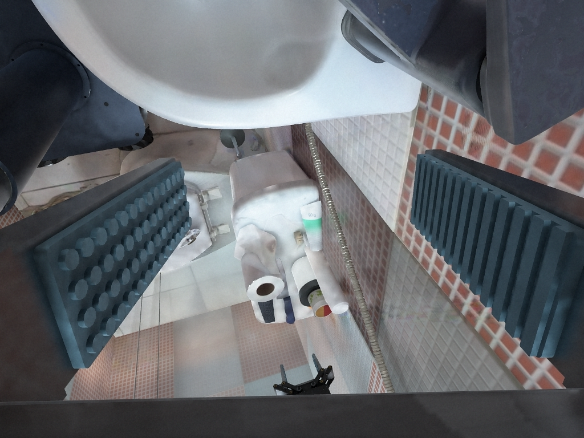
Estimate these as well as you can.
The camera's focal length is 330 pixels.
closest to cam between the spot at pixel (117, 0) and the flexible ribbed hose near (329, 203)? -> In the depth comparison of the spot at pixel (117, 0) and the flexible ribbed hose near (329, 203), the closer one is the spot at pixel (117, 0).
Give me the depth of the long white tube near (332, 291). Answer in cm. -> The camera is separated from the long white tube near (332, 291) by 77.5 cm.
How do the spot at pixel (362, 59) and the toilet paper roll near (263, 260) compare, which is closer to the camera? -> Comparing how far the spot at pixel (362, 59) and the toilet paper roll near (263, 260) are from the camera, the nearer is the spot at pixel (362, 59).
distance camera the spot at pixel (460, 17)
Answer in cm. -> From the lens, the spot at pixel (460, 17) is about 18.6 cm away.
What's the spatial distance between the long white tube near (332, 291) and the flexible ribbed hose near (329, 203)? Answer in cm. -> Straight-line distance, the long white tube near (332, 291) to the flexible ribbed hose near (329, 203): 24.1 cm.
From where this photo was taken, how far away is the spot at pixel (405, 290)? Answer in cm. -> The spot at pixel (405, 290) is at a depth of 49.7 cm.
